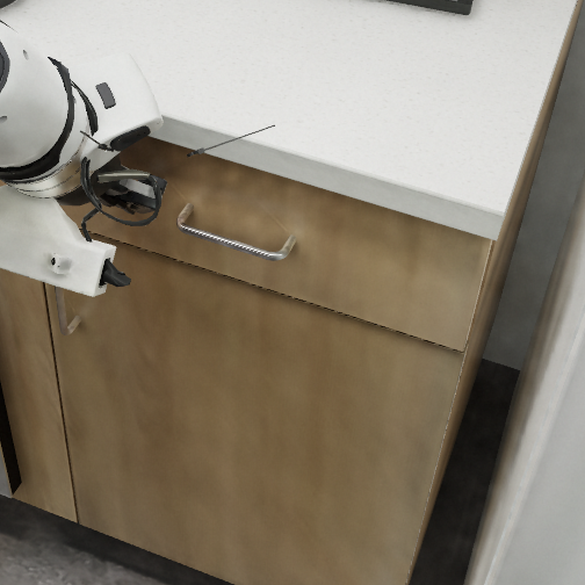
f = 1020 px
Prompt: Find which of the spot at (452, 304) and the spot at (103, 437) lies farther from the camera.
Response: The spot at (103, 437) is the more distant one.

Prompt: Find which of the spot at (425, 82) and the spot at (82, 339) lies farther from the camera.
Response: The spot at (82, 339) is the more distant one.

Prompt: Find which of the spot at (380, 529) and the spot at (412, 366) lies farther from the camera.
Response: The spot at (380, 529) is the more distant one.

